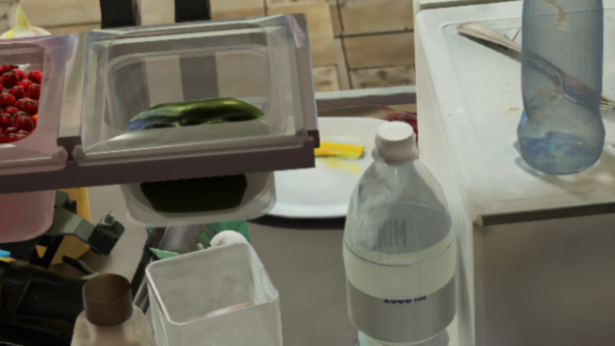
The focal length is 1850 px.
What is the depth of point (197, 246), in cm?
180.5
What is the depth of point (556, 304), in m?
1.481
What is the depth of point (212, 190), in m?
1.392
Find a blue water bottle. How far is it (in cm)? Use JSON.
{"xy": [571, 74], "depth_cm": 141.9}
